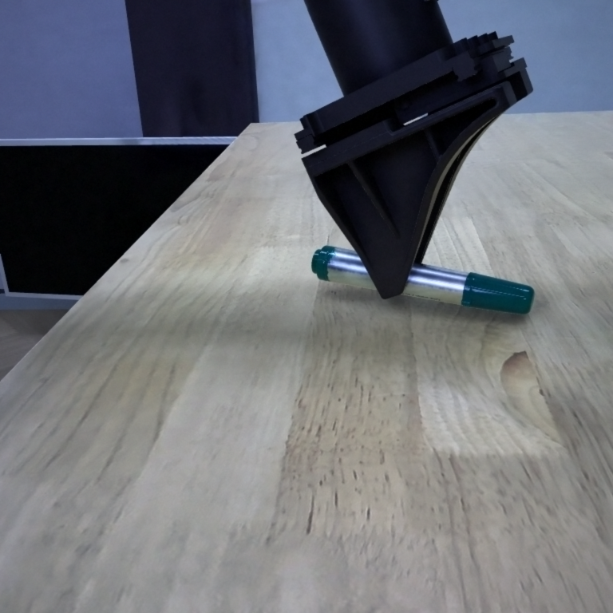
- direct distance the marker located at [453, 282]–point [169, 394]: 0.153 meters
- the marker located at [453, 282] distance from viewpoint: 0.369 meters
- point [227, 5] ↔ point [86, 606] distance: 1.845 meters
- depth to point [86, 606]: 0.204 meters
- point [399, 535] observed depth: 0.224 meters
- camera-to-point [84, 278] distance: 1.888 meters
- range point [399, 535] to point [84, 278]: 1.777 meters
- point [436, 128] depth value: 0.333 meters
